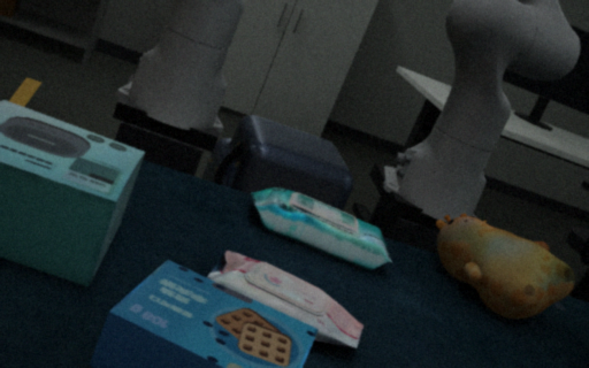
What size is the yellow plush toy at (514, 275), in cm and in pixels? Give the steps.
Real span ≈ 19.5 cm
Edge pixels: (437, 246), (566, 295)
Span in pixels = √((566 − 437)² + (295 − 246)²) = 138 px
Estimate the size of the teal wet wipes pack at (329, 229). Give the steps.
Real span ≈ 20.1 cm
Edge pixels: (253, 199), (389, 254)
Span in pixels = √((389 − 253)² + (254 − 199)²) = 147 px
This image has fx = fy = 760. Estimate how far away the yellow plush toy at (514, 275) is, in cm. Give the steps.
Depth = focal length × real span / span in pixels = 760 × 19.5 / 138 = 107.4 cm
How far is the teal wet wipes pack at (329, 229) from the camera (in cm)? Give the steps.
Depth = focal length × real span / span in pixels = 760 × 20.1 / 147 = 103.9 cm
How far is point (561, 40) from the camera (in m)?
1.28
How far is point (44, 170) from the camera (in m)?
0.71
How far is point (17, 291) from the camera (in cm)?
68.4
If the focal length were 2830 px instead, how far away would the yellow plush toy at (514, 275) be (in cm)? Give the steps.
Depth = focal length × real span / span in pixels = 2830 × 19.5 / 138 = 399.9 cm
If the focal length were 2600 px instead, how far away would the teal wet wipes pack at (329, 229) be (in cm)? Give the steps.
Depth = focal length × real span / span in pixels = 2600 × 20.1 / 147 = 355.5 cm
